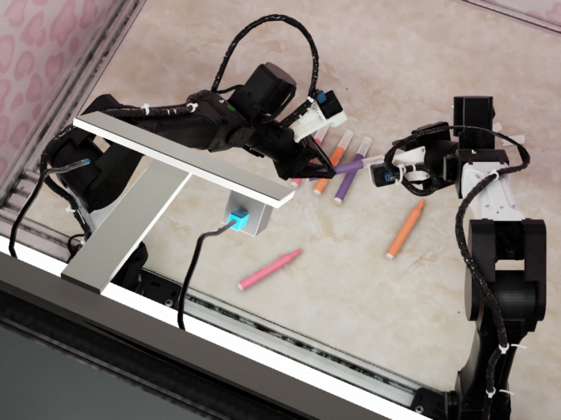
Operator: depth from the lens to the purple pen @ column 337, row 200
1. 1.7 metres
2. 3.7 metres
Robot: 1.
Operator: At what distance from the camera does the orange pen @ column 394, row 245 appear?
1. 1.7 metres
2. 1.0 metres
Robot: 1.
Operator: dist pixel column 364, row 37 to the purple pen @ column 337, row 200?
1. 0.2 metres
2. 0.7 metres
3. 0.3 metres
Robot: 3.
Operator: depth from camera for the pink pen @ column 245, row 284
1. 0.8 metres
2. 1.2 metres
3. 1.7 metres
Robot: 3.
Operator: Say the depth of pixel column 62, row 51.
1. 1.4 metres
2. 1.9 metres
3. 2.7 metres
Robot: 2.
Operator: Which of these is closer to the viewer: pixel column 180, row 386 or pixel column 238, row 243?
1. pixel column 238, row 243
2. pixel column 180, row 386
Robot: 2.
